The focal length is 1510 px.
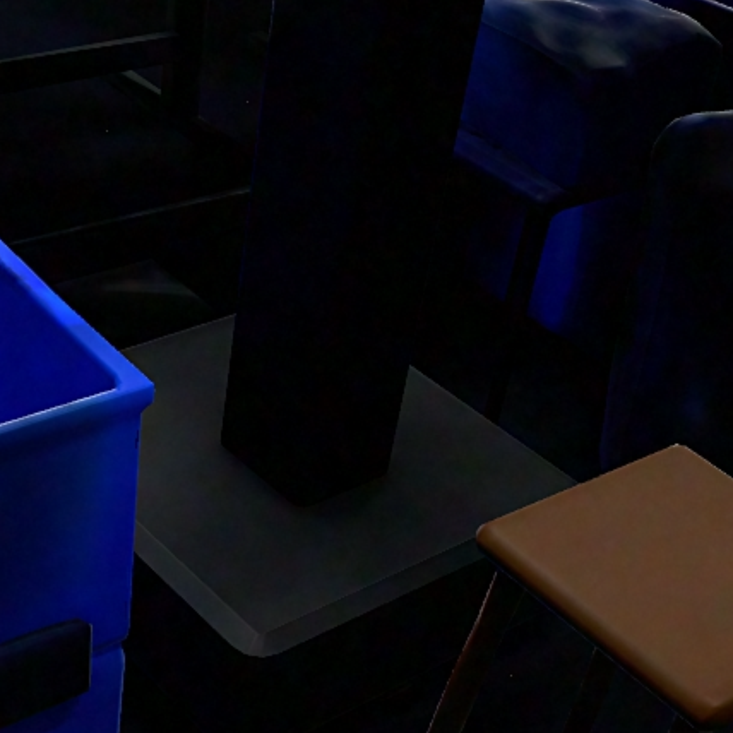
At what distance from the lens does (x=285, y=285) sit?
5.557ft

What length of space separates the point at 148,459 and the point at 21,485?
534 millimetres

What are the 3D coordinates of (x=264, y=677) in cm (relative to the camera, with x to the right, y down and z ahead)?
(-10.7, 33.0, 158.5)

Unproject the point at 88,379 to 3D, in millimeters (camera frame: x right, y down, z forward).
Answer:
(-256, 11, 1382)

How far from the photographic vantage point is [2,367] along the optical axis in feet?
4.982

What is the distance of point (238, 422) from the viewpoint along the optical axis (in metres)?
1.832

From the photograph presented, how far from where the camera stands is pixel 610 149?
214.0cm

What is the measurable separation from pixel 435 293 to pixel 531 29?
70.4 cm

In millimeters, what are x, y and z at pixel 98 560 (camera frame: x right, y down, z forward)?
(-253, 183, 1408)

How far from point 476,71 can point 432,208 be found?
0.580 metres

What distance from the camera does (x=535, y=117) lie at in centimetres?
213.5

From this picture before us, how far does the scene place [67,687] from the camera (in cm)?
143.2

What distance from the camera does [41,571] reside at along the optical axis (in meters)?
1.363

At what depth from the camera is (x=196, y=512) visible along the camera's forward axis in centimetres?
175.3

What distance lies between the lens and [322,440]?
5.737 feet
